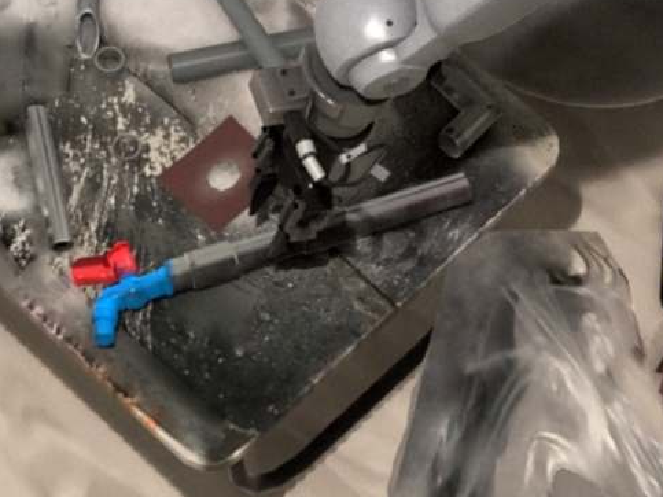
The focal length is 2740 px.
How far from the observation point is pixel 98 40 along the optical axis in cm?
251.2

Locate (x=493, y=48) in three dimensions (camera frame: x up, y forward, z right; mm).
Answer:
(195, 2684, 158)

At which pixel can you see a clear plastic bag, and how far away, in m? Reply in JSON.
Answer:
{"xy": [525, 456], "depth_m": 2.456}

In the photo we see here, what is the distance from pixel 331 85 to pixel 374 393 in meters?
0.547

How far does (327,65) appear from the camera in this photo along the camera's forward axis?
2131 millimetres

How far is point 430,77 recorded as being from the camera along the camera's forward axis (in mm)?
2510

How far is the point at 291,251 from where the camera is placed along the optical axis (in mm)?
2405

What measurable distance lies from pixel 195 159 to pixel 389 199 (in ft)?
0.597

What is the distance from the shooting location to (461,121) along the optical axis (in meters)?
2.462

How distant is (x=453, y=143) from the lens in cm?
247.9

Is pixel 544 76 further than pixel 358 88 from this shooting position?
Yes

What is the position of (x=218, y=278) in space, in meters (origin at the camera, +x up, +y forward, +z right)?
(-0.026, 2.392, -0.098)

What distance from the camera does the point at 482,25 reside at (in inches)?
81.26

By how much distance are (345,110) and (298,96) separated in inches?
1.54

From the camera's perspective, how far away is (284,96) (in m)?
2.157

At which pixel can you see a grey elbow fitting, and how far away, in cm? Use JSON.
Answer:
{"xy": [478, 111], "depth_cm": 246.6}

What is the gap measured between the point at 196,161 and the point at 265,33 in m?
0.131
